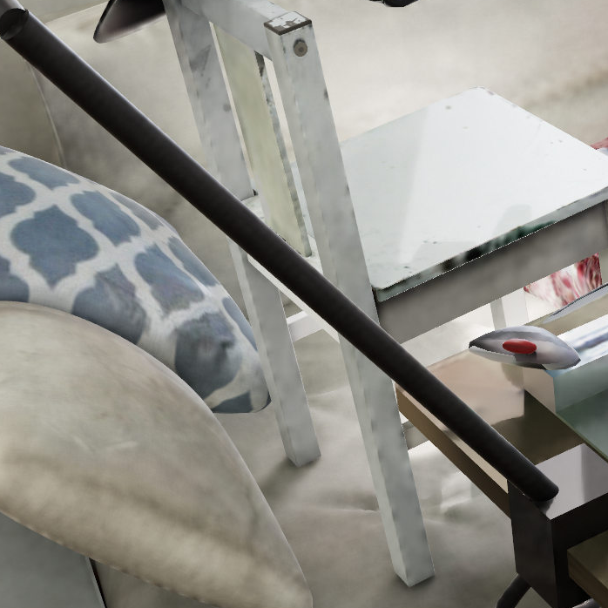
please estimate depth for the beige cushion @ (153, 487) 1.5 m
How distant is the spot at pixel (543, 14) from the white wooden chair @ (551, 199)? 0.6 m
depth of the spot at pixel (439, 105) 1.7 m
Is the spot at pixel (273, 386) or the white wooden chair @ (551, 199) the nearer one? The white wooden chair @ (551, 199)
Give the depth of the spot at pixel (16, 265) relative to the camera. 1.7 m
